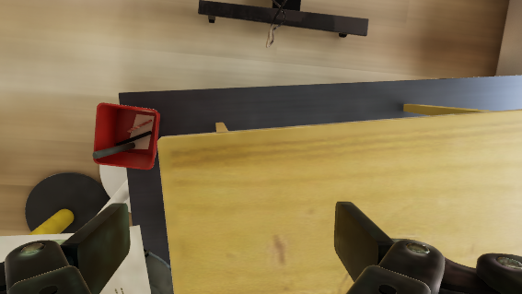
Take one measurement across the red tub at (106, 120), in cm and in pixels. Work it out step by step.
True size ~ 13.5 cm
Edges: (122, 166), (129, 106)
Size in the image = sqrt((129 - 122)**2 + (166 - 106)**2) = 60 px
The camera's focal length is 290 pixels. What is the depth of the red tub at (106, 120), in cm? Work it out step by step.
Depth = focal length * true size / size in the image = 290 * 13.5 / 60 = 65.2 cm
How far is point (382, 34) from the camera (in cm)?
117.3
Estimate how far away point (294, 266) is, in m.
0.244
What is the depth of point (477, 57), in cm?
122.5
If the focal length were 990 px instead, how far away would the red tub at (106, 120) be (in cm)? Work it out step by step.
Depth = focal length * true size / size in the image = 990 * 13.5 / 60 = 222.8 cm
